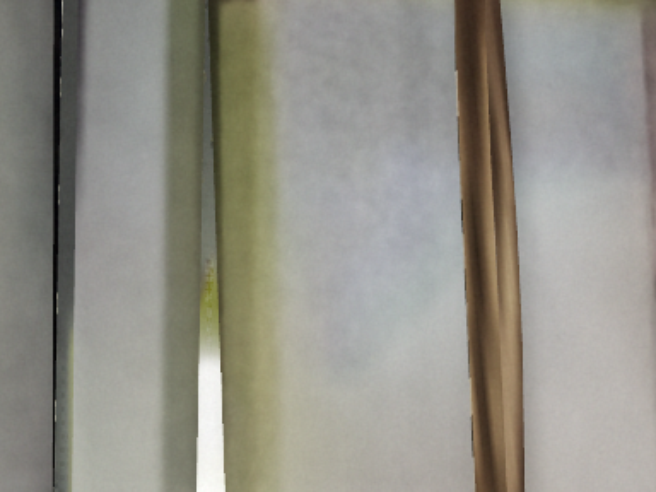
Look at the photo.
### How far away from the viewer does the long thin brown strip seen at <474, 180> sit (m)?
0.177 m.

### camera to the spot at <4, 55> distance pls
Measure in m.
0.220 m.

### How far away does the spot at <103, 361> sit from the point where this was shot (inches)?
7.7 in.

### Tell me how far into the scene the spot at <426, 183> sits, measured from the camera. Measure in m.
0.219 m.

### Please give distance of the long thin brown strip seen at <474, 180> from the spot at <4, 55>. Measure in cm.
16.4 cm.

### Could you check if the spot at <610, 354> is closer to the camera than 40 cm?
Yes.

